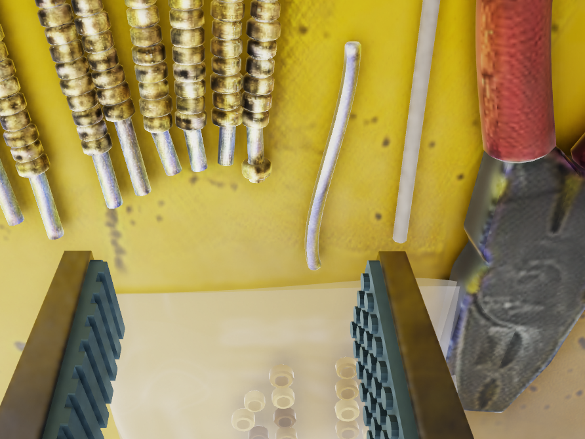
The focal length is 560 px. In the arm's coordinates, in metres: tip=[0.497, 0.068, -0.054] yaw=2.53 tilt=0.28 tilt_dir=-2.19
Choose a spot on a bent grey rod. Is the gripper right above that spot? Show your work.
Bent grey rod: at (311, 258)
Going straight down, the gripper lands at: (238, 204)
Offset right in the image ≈ 0.019 m
Offset up in the image ≈ -0.013 m
Image right, in the arm's axes = (cos(yaw), sin(yaw)) = (cos(2.53), sin(2.53)) = (-0.819, 0.574)
Image up, in the arm's axes = (-sin(yaw), cos(yaw)) = (-0.574, -0.819)
Move = offset right × image right + offset up × image up = 0.019 × (-0.819, 0.574) + (-0.013) × (-0.574, -0.819) = (-0.008, 0.022) m
Goal = tip + move = (0.497, 0.068) + (-0.008, 0.022) = (0.489, 0.090) m
Distance to move = √((-0.008)² + 0.022²) = 0.023 m
Lined up (within 0.02 m)? 0.023 ≥ 0.02, so no
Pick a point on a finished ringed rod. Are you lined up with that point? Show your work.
Finished ringed rod: at (193, 98)
Going straight down, the gripper lands at: (238, 204)
Offset right in the image ≈ -0.008 m
Offset up in the image ≈ 0.029 m
Image right, in the arm's axes = (cos(yaw), sin(yaw)) = (cos(2.53), sin(2.53)) = (-0.819, 0.574)
Image up, in the arm's axes = (-sin(yaw), cos(yaw)) = (-0.574, -0.819)
Move = offset right × image right + offset up × image up = -0.008 × (-0.819, 0.574) + 0.029 × (-0.574, -0.819) = (-0.010, -0.028) m
Goal = tip + move = (0.497, 0.068) + (-0.010, -0.028) = (0.487, 0.040) m
Distance to move = √((-0.010)² + (-0.028)²) = 0.030 m
Lined up (within 0.02 m)? 0.030 ≥ 0.02, so no
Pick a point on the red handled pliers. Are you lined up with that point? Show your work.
Red handled pliers: at (530, 209)
Going straight down, the gripper lands at: (238, 204)
Offset right in the image ≈ 0.065 m
Offset up in the image ≈ 0.007 m
Image right, in the arm's axes = (cos(yaw), sin(yaw)) = (cos(2.53), sin(2.53)) = (-0.819, 0.574)
Image up, in the arm's axes = (-sin(yaw), cos(yaw)) = (-0.574, -0.819)
Move = offset right × image right + offset up × image up = 0.065 × (-0.819, 0.574) + 0.007 × (-0.574, -0.819) = (-0.057, 0.032) m
Goal = tip + move = (0.497, 0.068) + (-0.057, 0.032) = (0.440, 0.100) m
Distance to move = √((-0.057)² + 0.032²) = 0.065 m
Lined up (within 0.02 m)? 0.065 ≥ 0.02, so no
